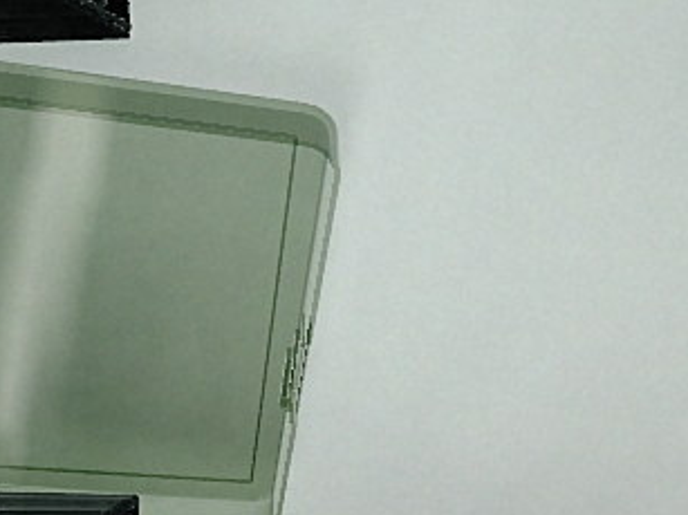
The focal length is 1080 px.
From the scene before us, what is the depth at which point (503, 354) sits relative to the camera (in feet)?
1.026

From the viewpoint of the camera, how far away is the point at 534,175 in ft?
0.864

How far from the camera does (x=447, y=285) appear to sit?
295 millimetres

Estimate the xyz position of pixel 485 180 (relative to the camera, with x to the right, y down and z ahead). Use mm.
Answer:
(35, -19, 266)

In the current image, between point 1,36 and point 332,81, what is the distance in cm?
8.2

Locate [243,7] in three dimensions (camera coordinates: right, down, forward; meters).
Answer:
(-0.021, -0.054, 0.241)

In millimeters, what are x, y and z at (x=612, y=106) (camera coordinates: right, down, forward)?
(62, -35, 246)

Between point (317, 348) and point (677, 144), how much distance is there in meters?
0.123

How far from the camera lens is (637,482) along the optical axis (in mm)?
352

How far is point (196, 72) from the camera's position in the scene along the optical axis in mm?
255

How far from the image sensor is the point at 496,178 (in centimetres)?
26.5

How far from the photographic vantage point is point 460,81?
0.247 m

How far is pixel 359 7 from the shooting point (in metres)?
0.237

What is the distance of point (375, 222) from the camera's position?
28.1cm
